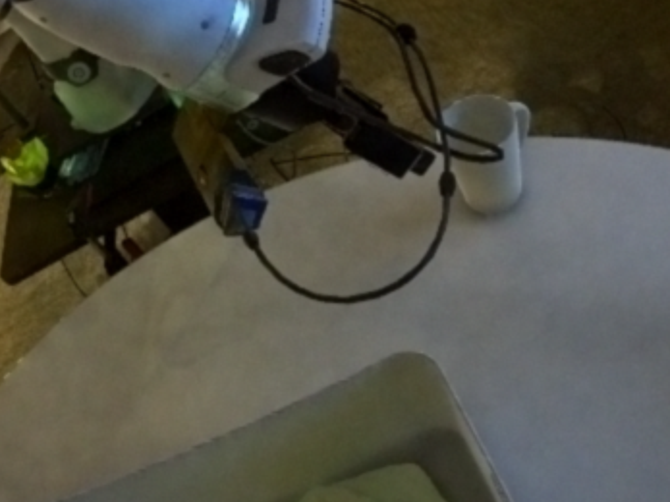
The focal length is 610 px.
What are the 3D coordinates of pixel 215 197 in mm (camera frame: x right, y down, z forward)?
(-79, -34, 392)

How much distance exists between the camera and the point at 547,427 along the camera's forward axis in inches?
19.23

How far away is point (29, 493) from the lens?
63.2 cm

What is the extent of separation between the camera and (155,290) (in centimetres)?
74.9

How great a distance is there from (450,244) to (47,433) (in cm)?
53.4

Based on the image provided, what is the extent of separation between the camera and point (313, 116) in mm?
428

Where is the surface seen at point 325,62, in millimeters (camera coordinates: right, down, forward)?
(-6, -133, 413)

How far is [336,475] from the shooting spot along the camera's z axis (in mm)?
525

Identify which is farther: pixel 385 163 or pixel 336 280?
pixel 336 280

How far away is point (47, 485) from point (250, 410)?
27.9 centimetres

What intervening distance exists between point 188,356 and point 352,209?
25.4cm

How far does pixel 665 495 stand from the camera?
41.6cm

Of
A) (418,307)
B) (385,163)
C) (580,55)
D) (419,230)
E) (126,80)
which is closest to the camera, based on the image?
(385,163)

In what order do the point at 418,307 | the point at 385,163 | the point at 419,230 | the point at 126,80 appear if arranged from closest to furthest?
the point at 385,163 → the point at 418,307 → the point at 419,230 → the point at 126,80

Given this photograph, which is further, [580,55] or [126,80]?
[580,55]

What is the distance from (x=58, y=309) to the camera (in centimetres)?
189.8

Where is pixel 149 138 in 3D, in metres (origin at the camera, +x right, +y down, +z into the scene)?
(-0.286, -0.172, 0.892)

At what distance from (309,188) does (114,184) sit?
0.315 m

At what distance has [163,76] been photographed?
1.199 ft

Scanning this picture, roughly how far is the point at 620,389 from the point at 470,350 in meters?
0.146

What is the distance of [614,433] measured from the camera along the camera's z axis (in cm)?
46.2

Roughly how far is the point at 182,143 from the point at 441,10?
6.058 ft

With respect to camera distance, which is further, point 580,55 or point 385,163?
point 580,55
